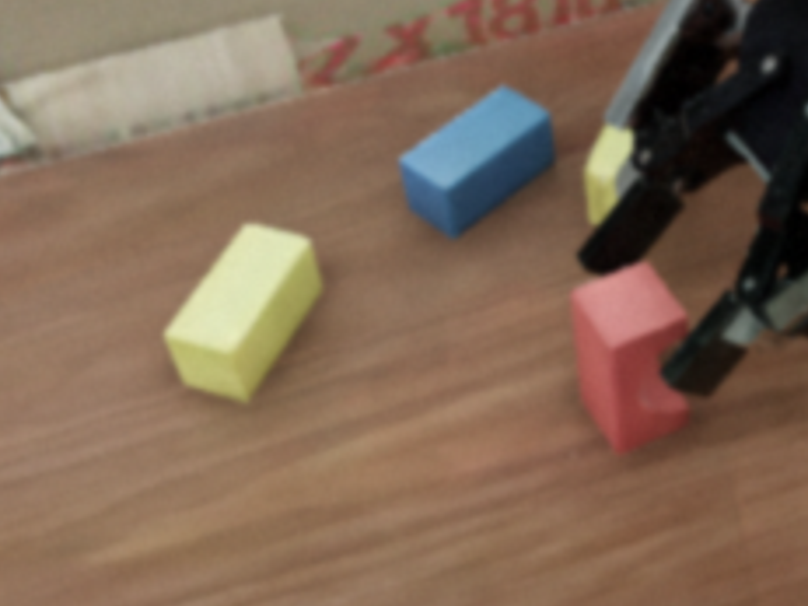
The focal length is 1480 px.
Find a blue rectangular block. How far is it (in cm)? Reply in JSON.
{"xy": [435, 183], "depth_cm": 58.2}
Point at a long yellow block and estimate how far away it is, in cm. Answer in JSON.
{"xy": [250, 306], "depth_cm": 54.1}
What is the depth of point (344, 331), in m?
0.570
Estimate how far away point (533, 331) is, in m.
0.565
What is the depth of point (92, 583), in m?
0.498
